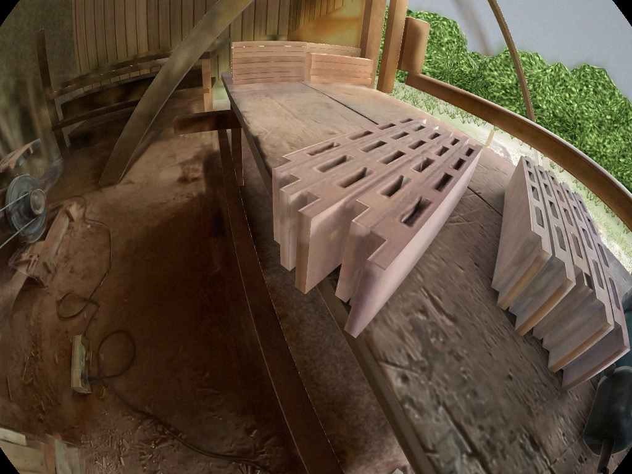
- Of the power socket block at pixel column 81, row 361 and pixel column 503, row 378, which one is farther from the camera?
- the power socket block at pixel column 81, row 361
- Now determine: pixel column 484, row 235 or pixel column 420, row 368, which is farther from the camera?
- pixel column 484, row 235
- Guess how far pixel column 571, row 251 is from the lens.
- approximately 16.3 centimetres
